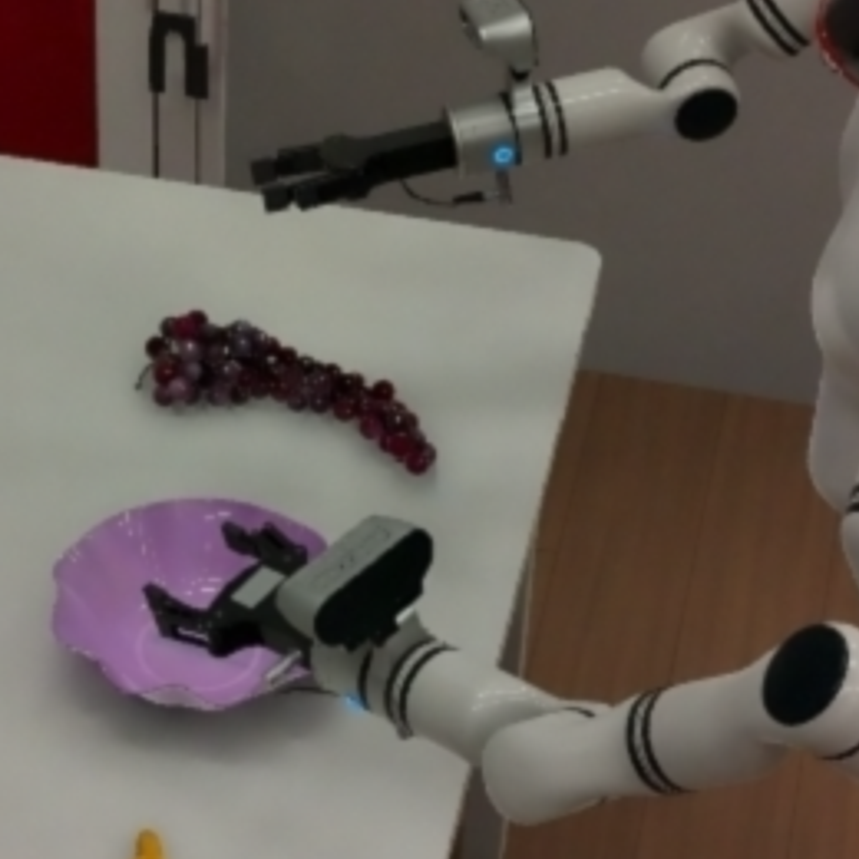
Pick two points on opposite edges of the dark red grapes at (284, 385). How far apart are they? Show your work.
True span ≈ 23.4 cm
Edge pixels: (145, 347), (419, 423)
Span in the image = √((419 - 145)² + (423 - 347)²) = 284 px
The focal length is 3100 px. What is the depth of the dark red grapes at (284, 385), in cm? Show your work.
Depth = focal length × true span / span in the image = 3100 × 23.4 / 284 = 255.4 cm
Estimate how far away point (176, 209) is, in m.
2.716
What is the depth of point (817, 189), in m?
3.502
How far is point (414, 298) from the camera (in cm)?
262.0
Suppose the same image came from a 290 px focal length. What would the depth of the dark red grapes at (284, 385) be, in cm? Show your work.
Depth = focal length × true span / span in the image = 290 × 23.4 / 284 = 23.9 cm
